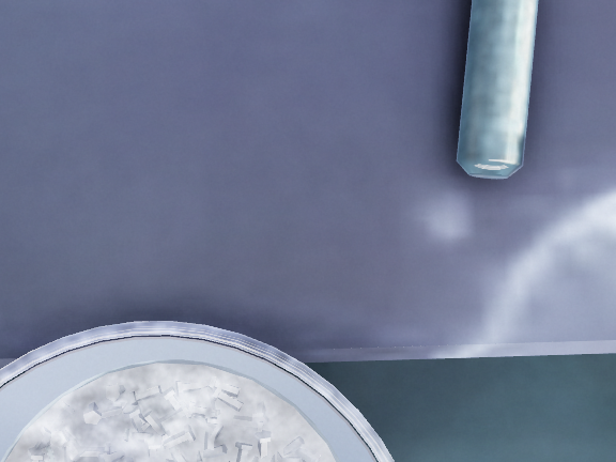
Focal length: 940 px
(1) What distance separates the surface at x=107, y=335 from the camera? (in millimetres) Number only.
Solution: 108
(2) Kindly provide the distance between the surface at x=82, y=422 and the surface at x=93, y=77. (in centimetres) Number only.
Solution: 4.8
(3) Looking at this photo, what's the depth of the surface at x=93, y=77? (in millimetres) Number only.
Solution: 134
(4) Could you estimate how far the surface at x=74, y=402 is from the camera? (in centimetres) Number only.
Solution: 12.6
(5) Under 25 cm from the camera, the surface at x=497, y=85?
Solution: yes
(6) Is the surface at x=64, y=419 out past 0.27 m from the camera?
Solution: no
